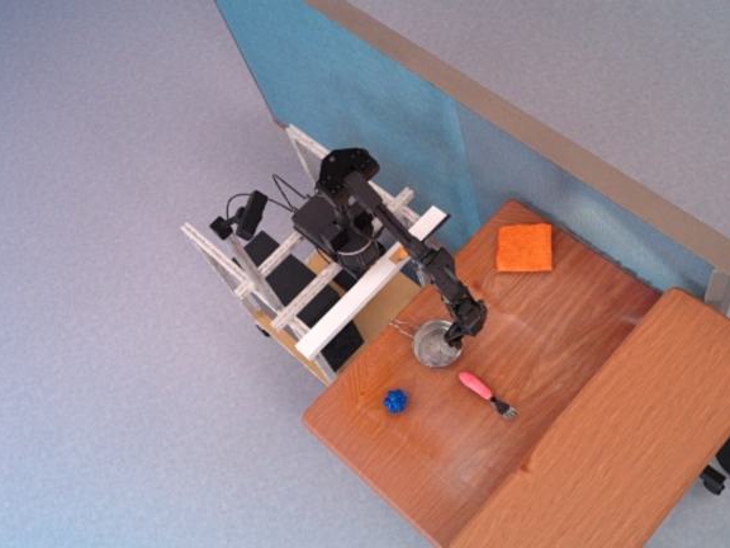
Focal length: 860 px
The nearer to the camera, of the surface at (213, 298) and the surface at (606, 197), is the surface at (606, 197).
Along the camera's viewing axis, the folded cloth at (531, 246) is 175 cm out.
The depth at the silver metal pan at (440, 357) is 169 cm.
Between the surface at (289, 374) and the fork at (474, 386), the more distant from the lens is the surface at (289, 374).
